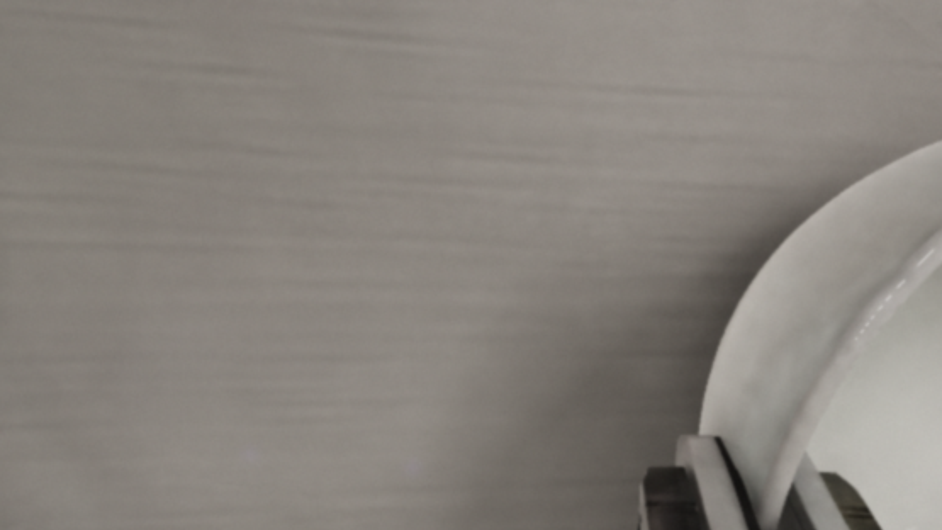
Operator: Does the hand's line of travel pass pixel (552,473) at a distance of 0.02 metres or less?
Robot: Nope.
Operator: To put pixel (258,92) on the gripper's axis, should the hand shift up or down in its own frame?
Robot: up
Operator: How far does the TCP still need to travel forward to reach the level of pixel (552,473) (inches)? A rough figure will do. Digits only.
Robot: 2
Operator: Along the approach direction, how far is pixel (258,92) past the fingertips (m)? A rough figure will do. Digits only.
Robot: 0.03
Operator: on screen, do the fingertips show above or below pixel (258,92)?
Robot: Below.
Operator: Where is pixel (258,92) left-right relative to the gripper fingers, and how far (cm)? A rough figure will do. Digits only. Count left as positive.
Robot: +8
